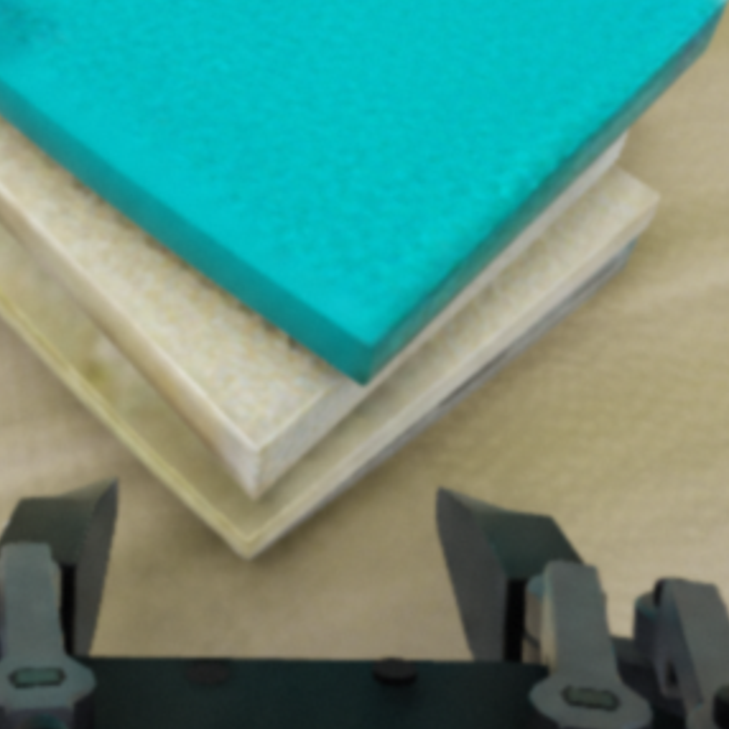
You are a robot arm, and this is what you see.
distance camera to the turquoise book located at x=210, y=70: 27.9 centimetres
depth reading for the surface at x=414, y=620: 31.5 centimetres
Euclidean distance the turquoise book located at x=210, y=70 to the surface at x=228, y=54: 0.6 centimetres
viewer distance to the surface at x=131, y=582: 31.2 centimetres
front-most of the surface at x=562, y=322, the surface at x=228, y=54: the surface at x=228, y=54
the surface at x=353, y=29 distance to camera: 28.9 centimetres
